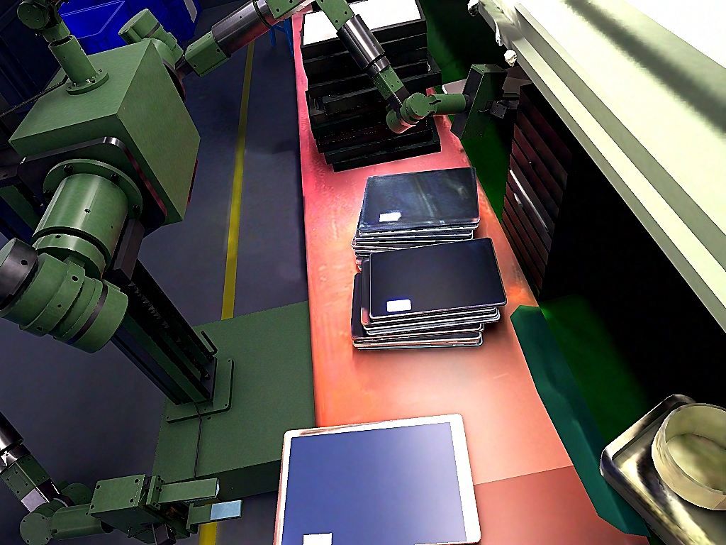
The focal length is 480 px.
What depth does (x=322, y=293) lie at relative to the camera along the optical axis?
1.02 m

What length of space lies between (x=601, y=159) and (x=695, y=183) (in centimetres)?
11.4

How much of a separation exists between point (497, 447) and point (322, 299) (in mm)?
445

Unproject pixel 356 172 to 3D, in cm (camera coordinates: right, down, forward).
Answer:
(-1.8, -26.6, 128.2)

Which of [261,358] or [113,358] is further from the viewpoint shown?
[113,358]

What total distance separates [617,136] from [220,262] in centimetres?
188.6

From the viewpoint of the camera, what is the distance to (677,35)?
0.63m

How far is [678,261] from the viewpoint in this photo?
450mm

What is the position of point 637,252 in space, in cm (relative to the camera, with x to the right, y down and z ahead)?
(48.0, -3.4, 84.8)

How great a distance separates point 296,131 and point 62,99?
2.16m

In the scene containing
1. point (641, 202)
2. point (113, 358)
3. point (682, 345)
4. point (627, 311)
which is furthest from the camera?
point (113, 358)

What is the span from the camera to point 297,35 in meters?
2.00

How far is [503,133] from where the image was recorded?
1.29 m

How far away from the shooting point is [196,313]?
6.568 ft

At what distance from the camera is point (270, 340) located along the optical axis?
4.936 feet

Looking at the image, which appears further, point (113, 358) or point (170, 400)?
point (113, 358)

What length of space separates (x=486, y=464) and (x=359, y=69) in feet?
2.92

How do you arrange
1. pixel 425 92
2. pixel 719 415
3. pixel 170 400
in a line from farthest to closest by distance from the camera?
pixel 170 400
pixel 425 92
pixel 719 415

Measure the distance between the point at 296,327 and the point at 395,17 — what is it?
905mm

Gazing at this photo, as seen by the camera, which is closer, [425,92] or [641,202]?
[641,202]

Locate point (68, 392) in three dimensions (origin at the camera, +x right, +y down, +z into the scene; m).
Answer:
(-1.127, 0.460, 1.853)

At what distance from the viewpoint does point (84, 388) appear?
6.074 ft

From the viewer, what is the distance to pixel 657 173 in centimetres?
48.9
